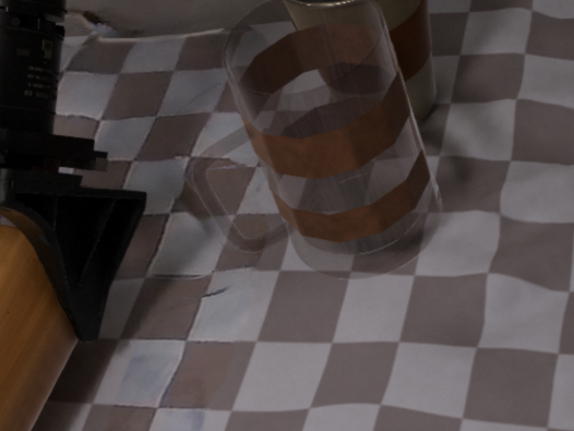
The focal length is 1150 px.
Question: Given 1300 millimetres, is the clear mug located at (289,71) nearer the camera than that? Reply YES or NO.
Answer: YES

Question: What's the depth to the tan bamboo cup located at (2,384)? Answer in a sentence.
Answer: Relative to the camera, the tan bamboo cup located at (2,384) sits at a depth of 536 millimetres.

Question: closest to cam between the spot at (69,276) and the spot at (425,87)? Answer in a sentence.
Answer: Between the spot at (69,276) and the spot at (425,87), the lens is nearest to the spot at (69,276).

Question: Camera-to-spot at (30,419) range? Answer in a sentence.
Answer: The spot at (30,419) is at a depth of 553 millimetres.

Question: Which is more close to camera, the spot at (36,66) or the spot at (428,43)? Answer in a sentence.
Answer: Comparing how far the spot at (36,66) and the spot at (428,43) are from the camera, the nearer is the spot at (36,66).

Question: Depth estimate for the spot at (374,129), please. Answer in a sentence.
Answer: The spot at (374,129) sits 528 millimetres from the camera.

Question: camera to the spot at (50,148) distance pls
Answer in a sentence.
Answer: Seen from the camera, the spot at (50,148) lies at a depth of 541 millimetres.

